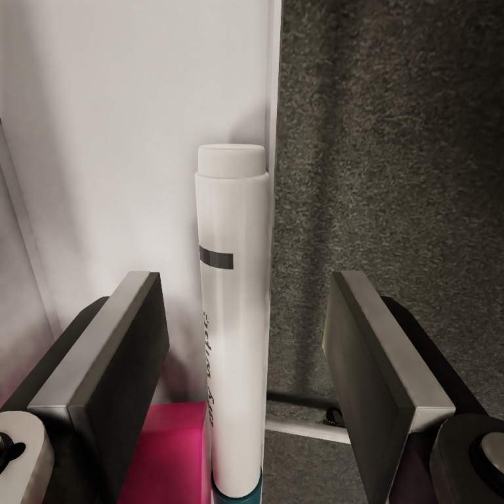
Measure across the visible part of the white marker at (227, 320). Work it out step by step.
Actual size ≈ 1.4 cm
Edge pixels: (203, 320), (264, 320)
Size in pixels = 264 - 203 = 61 px
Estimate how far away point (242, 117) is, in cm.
6.6
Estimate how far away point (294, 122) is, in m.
0.672
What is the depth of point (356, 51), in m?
0.600
